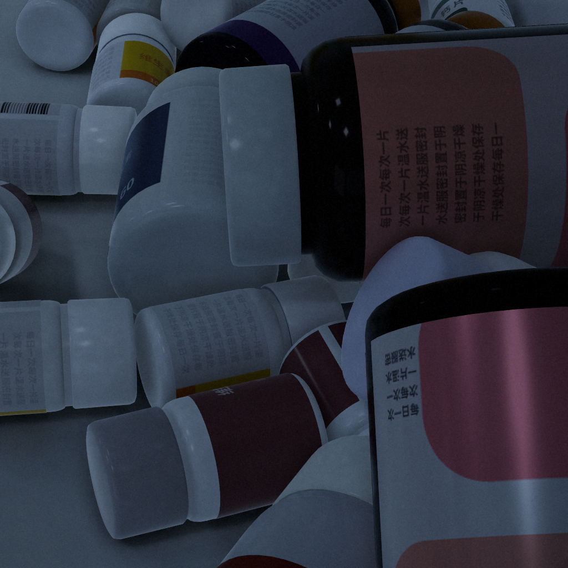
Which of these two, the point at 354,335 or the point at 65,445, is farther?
the point at 65,445

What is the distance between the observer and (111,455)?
297 millimetres

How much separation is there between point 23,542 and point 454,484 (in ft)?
0.447

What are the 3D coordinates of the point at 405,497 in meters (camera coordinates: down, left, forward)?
(0.038, -0.021, 0.225)

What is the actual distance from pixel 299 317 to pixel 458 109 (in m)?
0.077

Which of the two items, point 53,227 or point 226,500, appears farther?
point 53,227

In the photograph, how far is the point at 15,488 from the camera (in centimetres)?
32.6

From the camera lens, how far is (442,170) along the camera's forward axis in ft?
0.970

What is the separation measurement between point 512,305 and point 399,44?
0.109 metres

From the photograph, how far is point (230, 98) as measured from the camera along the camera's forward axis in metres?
0.304

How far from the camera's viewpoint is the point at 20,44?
487 millimetres

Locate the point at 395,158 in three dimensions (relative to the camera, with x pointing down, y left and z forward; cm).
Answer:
(-2.9, -2.6, 29.5)

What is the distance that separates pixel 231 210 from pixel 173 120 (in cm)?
8.5

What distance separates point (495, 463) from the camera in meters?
0.214

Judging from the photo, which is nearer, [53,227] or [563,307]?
[563,307]

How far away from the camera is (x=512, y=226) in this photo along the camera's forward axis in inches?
11.92

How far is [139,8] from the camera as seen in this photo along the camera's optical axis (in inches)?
18.69

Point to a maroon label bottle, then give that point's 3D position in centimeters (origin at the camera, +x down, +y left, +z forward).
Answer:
(254, 422), at (3.3, 0.7, 30.7)
